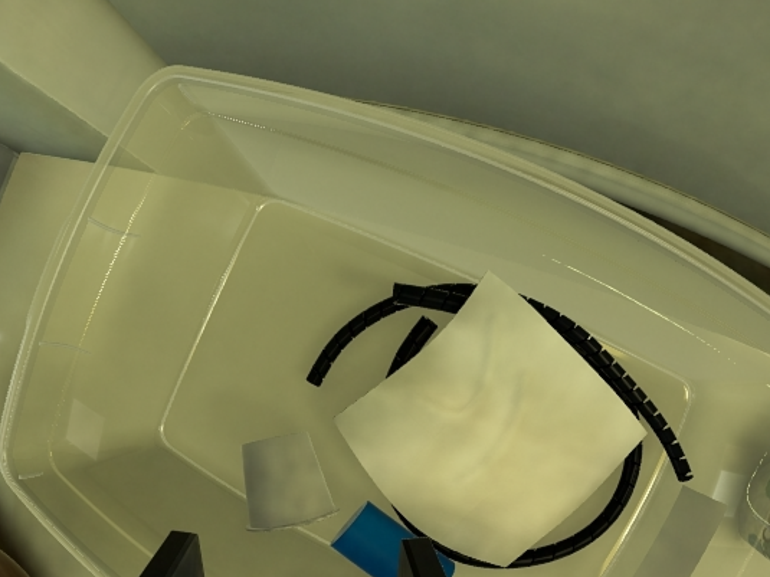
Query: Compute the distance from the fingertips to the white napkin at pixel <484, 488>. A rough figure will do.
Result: About 0.14 m.
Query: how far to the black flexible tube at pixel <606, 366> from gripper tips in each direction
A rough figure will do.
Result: 0.15 m right, 0.03 m up, 0.09 m forward.
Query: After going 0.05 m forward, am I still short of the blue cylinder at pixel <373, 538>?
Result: Yes.
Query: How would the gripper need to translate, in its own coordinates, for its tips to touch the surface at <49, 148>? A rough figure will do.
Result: 0.25 m left, 0.20 m up, 0.22 m forward.
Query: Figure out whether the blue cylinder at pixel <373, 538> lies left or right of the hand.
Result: Right.
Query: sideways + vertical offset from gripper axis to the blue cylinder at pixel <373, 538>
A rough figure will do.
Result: 0.03 m right, 0.05 m down.
